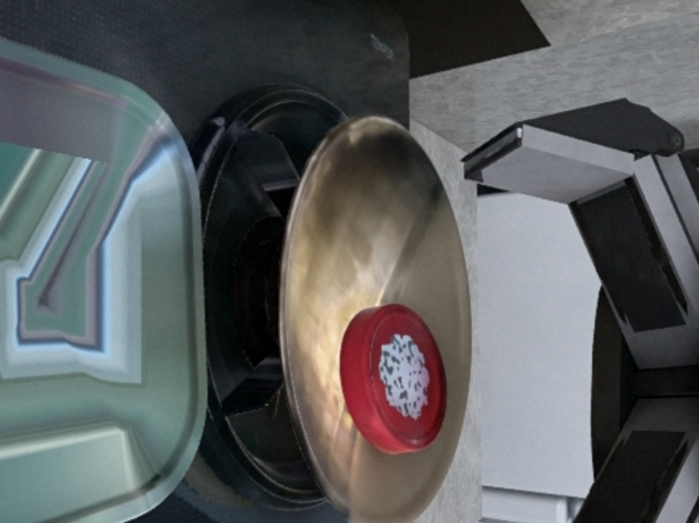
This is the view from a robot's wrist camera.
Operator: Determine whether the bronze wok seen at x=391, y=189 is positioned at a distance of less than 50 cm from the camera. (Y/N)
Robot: Y.
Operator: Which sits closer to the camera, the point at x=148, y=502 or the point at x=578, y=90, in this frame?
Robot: point at x=148, y=502
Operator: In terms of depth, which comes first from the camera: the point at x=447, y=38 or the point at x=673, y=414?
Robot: point at x=673, y=414
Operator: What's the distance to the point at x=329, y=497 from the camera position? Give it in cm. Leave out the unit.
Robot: 27.4
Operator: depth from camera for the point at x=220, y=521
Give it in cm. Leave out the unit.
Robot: 27.5
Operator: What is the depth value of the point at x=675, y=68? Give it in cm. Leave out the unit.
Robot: 78.6
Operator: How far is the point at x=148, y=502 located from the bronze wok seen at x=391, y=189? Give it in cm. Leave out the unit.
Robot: 26.6
